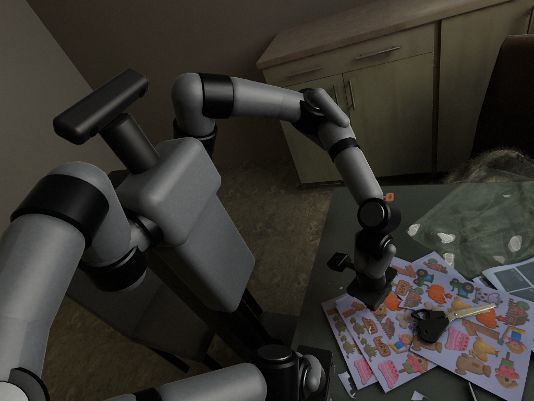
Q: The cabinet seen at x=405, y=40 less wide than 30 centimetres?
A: yes
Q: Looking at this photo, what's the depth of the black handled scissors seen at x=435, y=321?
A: approximately 62.9 centimetres
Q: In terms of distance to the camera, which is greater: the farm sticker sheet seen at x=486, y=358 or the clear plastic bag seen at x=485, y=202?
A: the clear plastic bag
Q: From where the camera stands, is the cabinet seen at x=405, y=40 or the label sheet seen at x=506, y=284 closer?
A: the label sheet
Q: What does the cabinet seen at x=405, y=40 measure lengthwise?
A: approximately 85.0 centimetres
